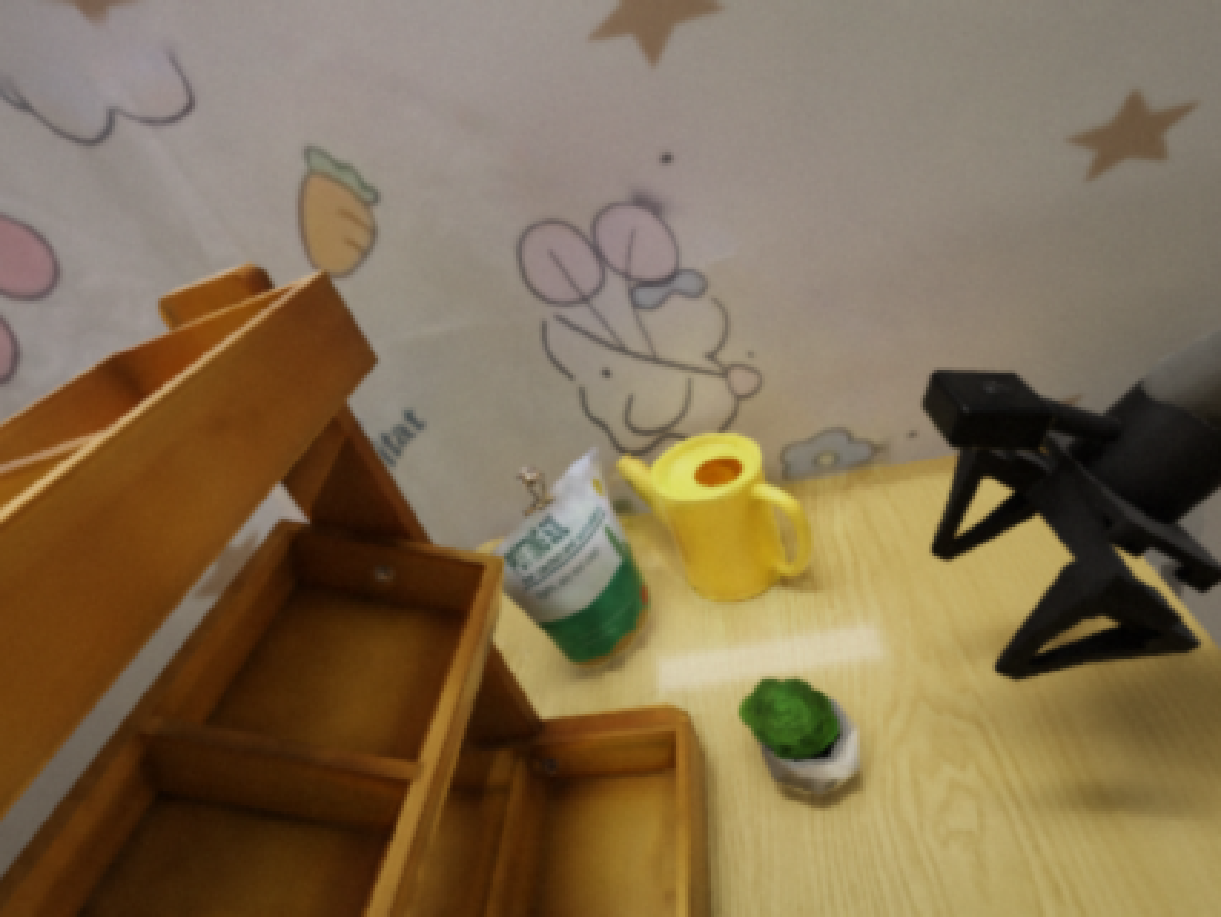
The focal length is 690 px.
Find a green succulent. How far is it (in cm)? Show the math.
Position in the image: (786, 740)
Edge pixels: (761, 753), (843, 710)
Apparent size = sqrt((843 - 761)^2 + (753 - 710)^2) = 93 px
Real size ≈ 6.0 cm
Depth = focal length * real size / apparent size = 690 * 6.0 / 93 = 44.5 cm
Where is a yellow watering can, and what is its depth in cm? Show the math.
Position in the image: (703, 491)
Edge pixels: (680, 441), (771, 586)
Apparent size = sqrt((771 - 680)^2 + (586 - 441)^2) = 171 px
Real size ≈ 15.0 cm
Depth = focal length * real size / apparent size = 690 * 15.0 / 171 = 60.5 cm
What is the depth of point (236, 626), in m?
0.353
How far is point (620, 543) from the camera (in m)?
0.578
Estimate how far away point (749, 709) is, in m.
0.468
